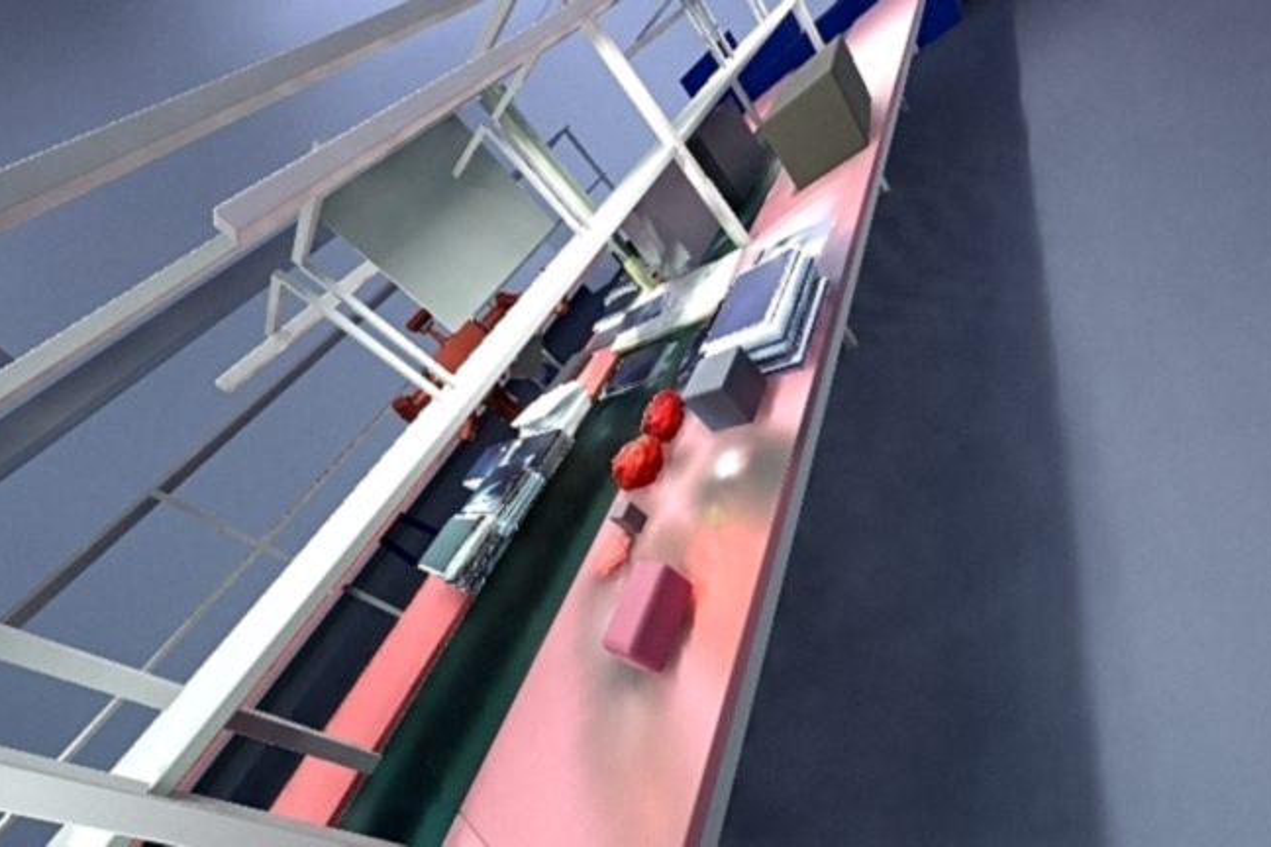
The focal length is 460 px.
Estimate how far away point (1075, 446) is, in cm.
122.4
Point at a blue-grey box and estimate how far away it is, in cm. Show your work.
Pixel: (722, 398)
Edges: (696, 417), (756, 364)
Apparent size = √((756 - 696)² + (417 - 364)²) = 80 px
True size ≈ 17.8 cm
Depth = focal length · true size / apparent size = 460 · 17.8 / 80 = 102.3 cm
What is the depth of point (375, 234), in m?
1.39
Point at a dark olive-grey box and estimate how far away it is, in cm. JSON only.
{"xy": [809, 130], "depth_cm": 159.1}
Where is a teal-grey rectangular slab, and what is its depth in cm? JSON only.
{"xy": [448, 544], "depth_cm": 141.2}
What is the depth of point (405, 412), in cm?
212.7
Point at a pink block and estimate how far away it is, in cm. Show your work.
Pixel: (642, 638)
Edges: (618, 602), (678, 626)
Apparent size = √((678 - 618)² + (626 - 602)²) = 65 px
True size ≈ 10.7 cm
Depth = focal length · true size / apparent size = 460 · 10.7 / 65 = 75.7 cm
